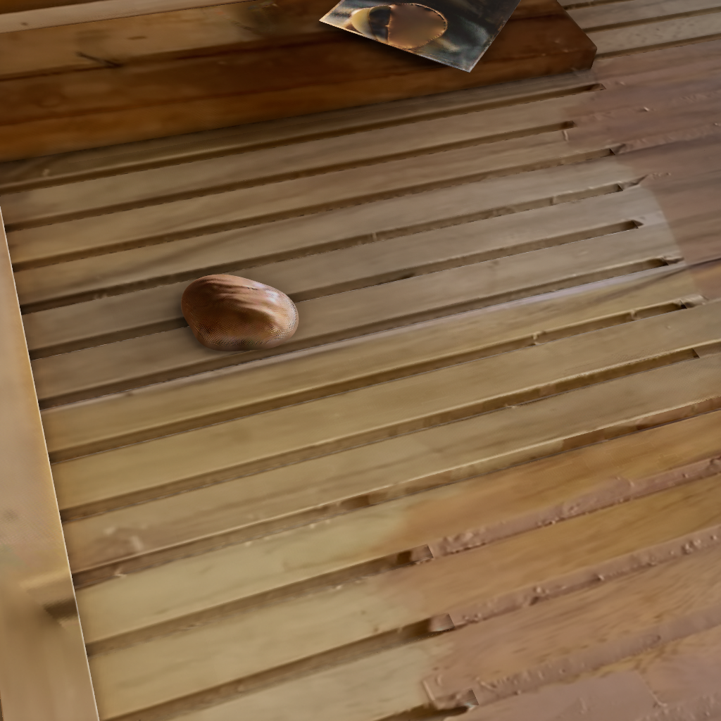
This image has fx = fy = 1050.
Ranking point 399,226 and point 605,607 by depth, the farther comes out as point 399,226.
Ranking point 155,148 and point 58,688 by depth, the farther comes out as point 155,148.
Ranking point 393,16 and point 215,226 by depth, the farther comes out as point 393,16.
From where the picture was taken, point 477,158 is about 23in away.
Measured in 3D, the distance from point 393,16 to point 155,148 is 7in.
